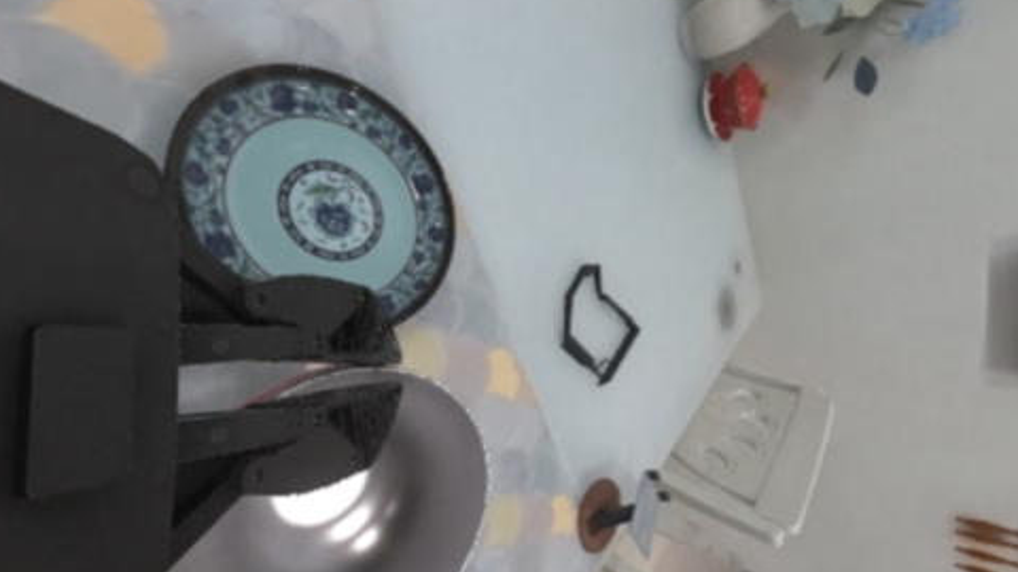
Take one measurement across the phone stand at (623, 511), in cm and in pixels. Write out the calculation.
Real size ≈ 10.2 cm
Edges: (581, 507), (657, 515)
Apparent size = √((657 - 581)² + (515 - 507)²) = 76 px
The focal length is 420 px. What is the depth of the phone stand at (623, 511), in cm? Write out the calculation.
Depth = focal length · real size / apparent size = 420 · 10.2 / 76 = 56.4 cm
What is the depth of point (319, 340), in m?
0.12
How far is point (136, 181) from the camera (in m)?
0.06
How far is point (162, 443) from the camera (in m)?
0.07
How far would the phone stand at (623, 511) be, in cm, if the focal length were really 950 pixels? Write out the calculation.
Depth = focal length · real size / apparent size = 950 · 10.2 / 76 = 127.5 cm
